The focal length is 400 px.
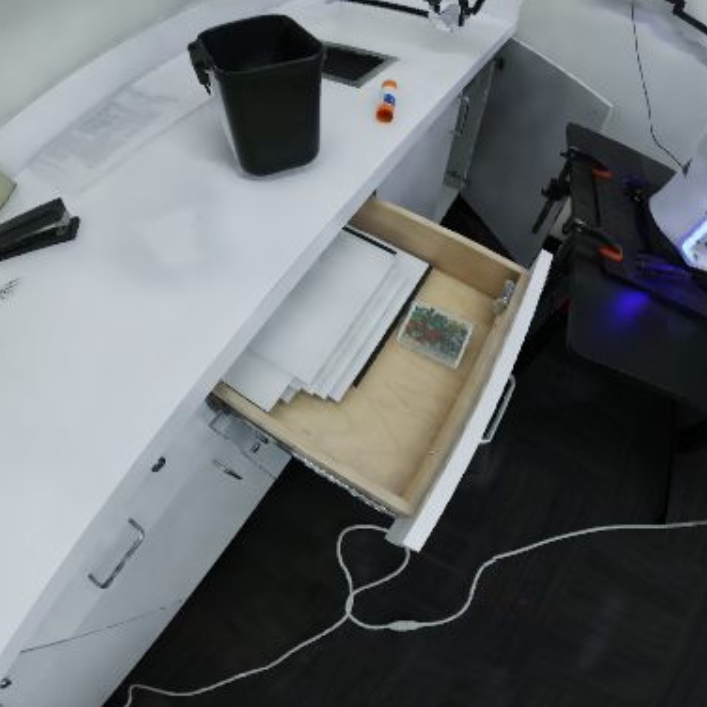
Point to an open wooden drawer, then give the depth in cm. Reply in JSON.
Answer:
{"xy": [399, 446], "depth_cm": 50.4}

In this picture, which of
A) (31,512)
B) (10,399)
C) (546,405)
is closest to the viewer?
(31,512)

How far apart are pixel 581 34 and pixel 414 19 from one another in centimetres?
50.2

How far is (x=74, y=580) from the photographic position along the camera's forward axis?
0.35 m

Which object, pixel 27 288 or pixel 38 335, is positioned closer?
pixel 38 335

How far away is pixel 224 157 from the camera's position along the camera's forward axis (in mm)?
502

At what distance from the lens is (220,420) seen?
0.56 metres

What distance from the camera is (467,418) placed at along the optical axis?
0.44 m

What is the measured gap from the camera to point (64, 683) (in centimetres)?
43.7

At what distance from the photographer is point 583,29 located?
0.74m

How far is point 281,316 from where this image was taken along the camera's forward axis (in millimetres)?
540

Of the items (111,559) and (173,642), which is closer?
(111,559)

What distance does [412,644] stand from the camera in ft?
3.15

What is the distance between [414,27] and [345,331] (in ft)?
2.58

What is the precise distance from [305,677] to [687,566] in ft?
4.52

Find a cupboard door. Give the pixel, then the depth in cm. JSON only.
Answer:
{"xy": [93, 675], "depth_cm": 54.5}

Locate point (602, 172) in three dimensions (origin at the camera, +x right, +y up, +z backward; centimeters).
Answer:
(47.5, 32.5, -60.6)

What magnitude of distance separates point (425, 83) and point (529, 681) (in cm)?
158.5

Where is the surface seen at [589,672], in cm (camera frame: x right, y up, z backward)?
(79.0, -105.4, -88.5)

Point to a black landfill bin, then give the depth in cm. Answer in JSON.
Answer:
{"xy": [243, 57], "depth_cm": 44.7}
